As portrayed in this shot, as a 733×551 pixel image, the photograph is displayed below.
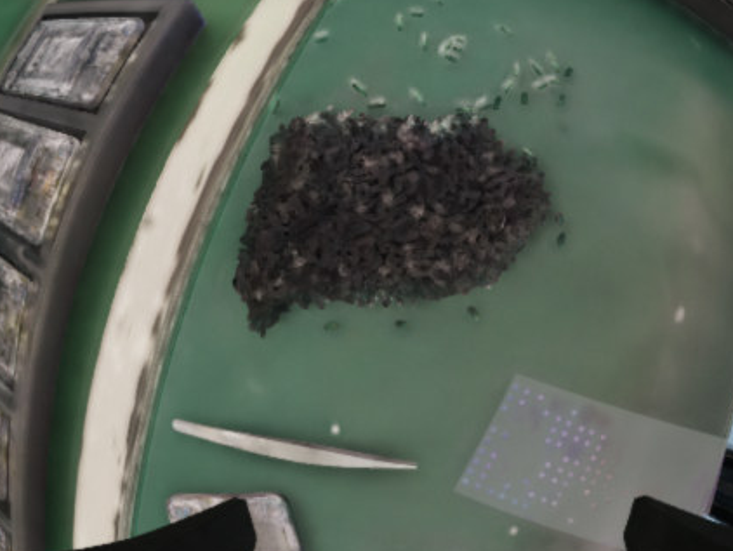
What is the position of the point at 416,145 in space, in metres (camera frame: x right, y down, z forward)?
(0.024, -0.064, 0.199)

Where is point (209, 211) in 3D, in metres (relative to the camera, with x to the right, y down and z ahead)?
(-0.088, -0.034, 0.223)

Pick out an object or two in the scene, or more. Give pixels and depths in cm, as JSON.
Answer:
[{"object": "tray", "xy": [49, 298], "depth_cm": 21.8}]

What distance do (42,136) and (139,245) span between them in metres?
0.13

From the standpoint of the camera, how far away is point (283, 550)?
0.18 meters

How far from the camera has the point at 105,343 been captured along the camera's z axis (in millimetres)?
217

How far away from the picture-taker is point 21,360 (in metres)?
0.21

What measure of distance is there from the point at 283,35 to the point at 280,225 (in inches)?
5.07

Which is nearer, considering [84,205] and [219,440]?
[219,440]

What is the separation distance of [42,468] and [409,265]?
298 millimetres

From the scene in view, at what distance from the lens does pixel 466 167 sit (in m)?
0.20

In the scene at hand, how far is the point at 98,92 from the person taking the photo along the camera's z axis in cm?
22.9

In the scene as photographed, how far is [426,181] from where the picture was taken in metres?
0.19

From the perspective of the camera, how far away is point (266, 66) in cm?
22.9

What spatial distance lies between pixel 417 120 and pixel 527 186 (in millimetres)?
68

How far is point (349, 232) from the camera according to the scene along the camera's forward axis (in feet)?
0.64

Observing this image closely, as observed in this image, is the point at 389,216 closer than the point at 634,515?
No

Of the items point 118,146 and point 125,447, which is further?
point 118,146
